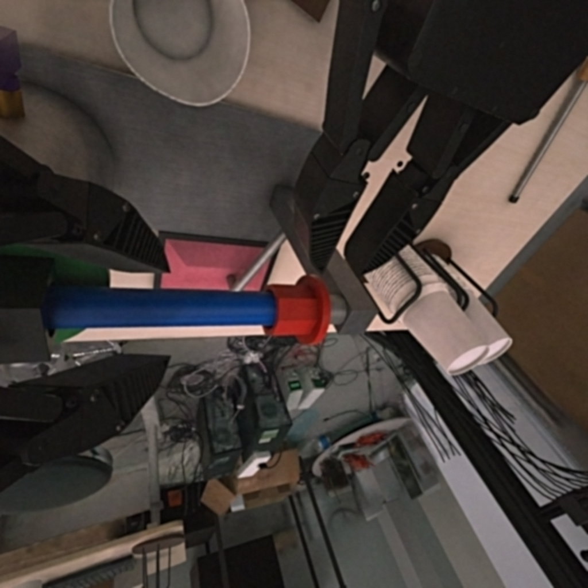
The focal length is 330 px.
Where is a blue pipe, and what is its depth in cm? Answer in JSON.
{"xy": [77, 307], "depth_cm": 16.7}
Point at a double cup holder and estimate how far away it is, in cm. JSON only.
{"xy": [441, 250], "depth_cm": 52.7}
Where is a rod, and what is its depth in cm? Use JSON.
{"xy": [530, 170], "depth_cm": 47.1}
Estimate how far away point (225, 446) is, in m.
1.523
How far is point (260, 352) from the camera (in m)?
1.647
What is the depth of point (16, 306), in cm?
14.4
